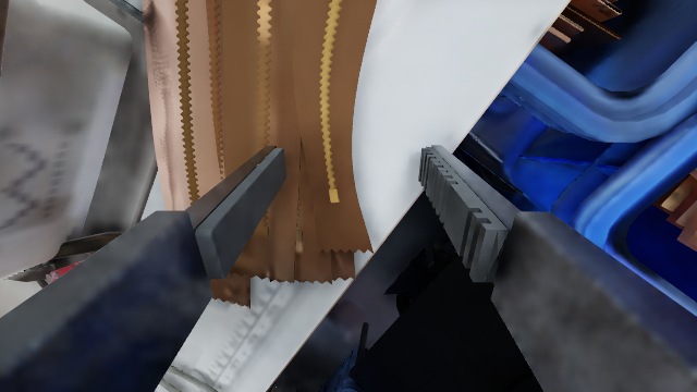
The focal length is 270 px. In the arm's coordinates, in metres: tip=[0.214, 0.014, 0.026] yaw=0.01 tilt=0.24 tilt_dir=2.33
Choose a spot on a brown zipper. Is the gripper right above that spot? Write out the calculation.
Brown zipper: at (326, 144)
Where the gripper would land: (359, 157)
Error right in the image ≈ -0.012 m
Error up in the image ≈ 0.006 m
Image right, in the arm's axes = (cos(yaw), sin(yaw)) = (cos(0.01), sin(0.01)) = (1.000, 0.010)
Image up, in the arm's axes = (-sin(yaw), cos(yaw)) = (-0.010, 1.000)
Move = error right · image right + error up · image up = -0.012 · (1.000, 0.010) + 0.006 · (-0.010, 1.000) = (-0.012, 0.006) m
Goal = tip + move = (0.214, 0.014) + (-0.012, 0.006) = (0.202, 0.020) m
Length of the move = √((-0.012)² + 0.006²) = 0.013 m
Lined up (within 0.02 m)? 0.013 < 0.02, so yes
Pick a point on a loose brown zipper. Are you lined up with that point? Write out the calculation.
Loose brown zipper: at (307, 256)
Where the gripper would land: (359, 157)
Error right in the image ≈ -0.023 m
Error up in the image ≈ -0.046 m
Image right, in the arm's axes = (cos(yaw), sin(yaw)) = (cos(0.01), sin(0.01)) = (1.000, 0.010)
Image up, in the arm's axes = (-sin(yaw), cos(yaw)) = (-0.010, 1.000)
Move = error right · image right + error up · image up = -0.023 · (1.000, 0.010) + (-0.046) · (-0.010, 1.000) = (-0.023, -0.046) m
Goal = tip + move = (0.214, 0.014) + (-0.023, -0.046) = (0.191, -0.032) m
Length of the move = √((-0.023)² + (-0.046)²) = 0.051 m
Lined up (within 0.02 m)? 0.051 ≥ 0.02, so no
